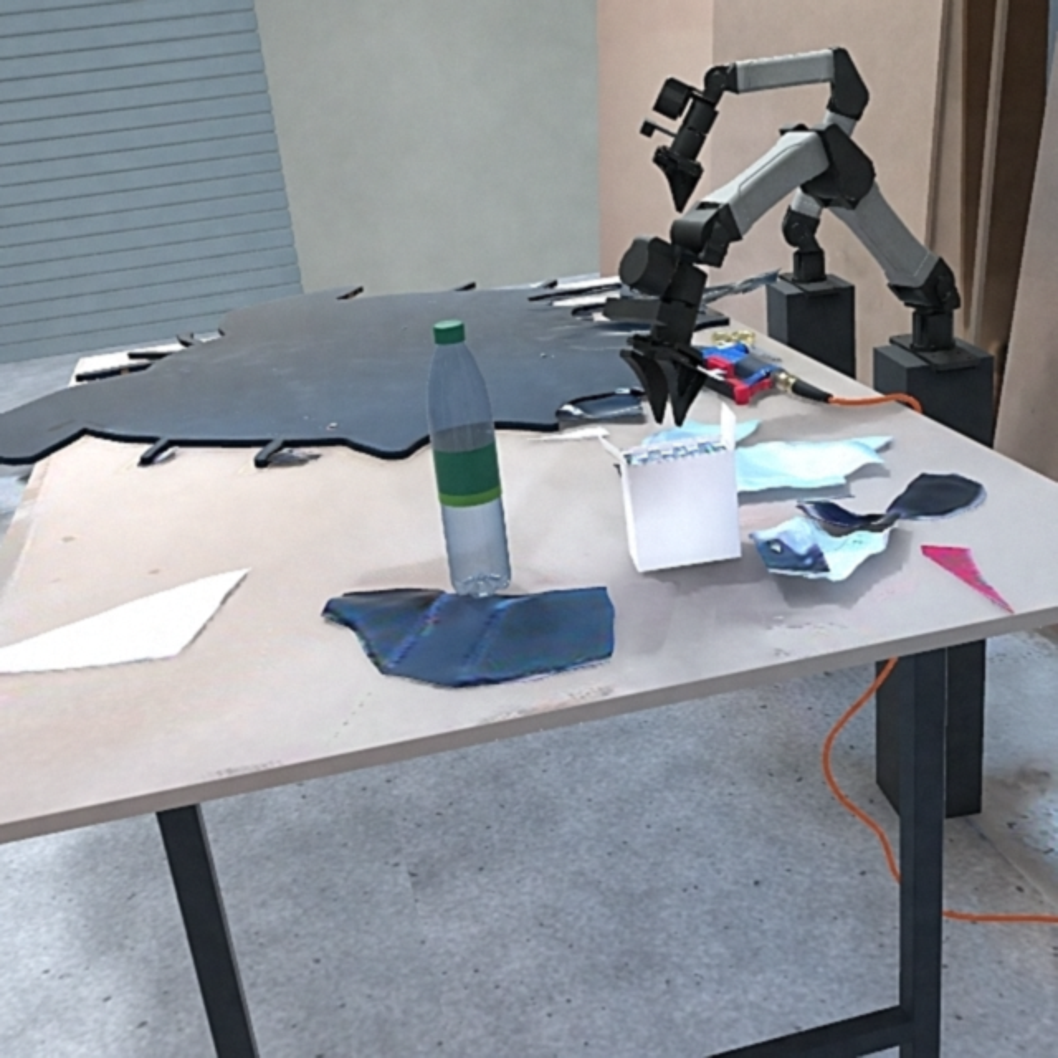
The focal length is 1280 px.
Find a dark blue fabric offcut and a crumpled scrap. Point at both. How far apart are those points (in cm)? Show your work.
Dark blue fabric offcut: at (582, 632), depth: about 122.7 cm
Crumpled scrap: at (797, 554), depth: about 127.3 cm
Difference across the image: about 22.8 cm
Depth difference = 127.3 - 122.7 = 4.6 cm
Straight-line distance = sqrt(difference across the image^2 + depth difference^2) = sqrt(22.8^2 + 4.6^2) = 23.3 cm
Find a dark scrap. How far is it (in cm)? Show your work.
Location: (924, 505)
Edges: (898, 496), (986, 496)
Size in the image = 986 - 898 = 88 px
Actual size: about 9.6 cm
Depth = focal length * actual size / size in the image = 1280 * 9.6 / 88 = 139.6 cm
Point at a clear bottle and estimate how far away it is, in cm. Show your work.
Location: (481, 488)
Edges: (451, 344), (482, 596)
Size in the image = sqrt((482 - 451)^2 + (596 - 344)^2) = 254 px
Actual size: about 26.1 cm
Depth = focal length * actual size / size in the image = 1280 * 26.1 / 254 = 131.5 cm
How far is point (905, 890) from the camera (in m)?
1.57
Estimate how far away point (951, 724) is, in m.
2.20
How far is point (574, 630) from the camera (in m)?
1.23
